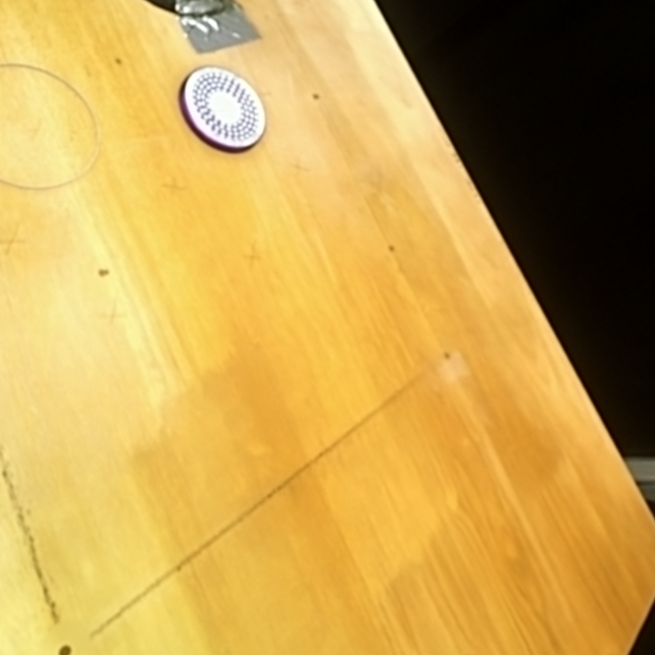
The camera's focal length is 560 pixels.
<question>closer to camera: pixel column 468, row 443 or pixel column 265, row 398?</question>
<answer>Looks like pixel column 265, row 398.</answer>
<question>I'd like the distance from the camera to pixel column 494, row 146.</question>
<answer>Maybe 78.6 centimeters.</answer>
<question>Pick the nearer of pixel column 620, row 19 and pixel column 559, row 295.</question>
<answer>Closer: pixel column 620, row 19</answer>
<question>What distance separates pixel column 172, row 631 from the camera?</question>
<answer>Depth: 27.4 centimeters.</answer>
